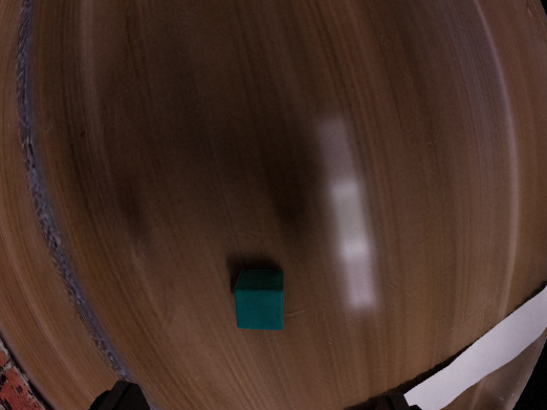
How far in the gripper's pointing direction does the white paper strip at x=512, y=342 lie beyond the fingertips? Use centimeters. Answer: 8.4
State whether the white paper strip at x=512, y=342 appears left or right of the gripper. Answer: right
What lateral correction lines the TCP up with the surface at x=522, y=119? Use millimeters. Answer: right 188
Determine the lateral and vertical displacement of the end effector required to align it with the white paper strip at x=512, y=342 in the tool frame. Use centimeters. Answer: right 24.4 / down 8.0
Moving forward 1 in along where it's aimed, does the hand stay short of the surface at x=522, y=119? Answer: Yes.
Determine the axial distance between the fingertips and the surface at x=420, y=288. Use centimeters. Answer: 8.5
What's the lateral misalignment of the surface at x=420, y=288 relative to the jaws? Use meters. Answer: right 0.104
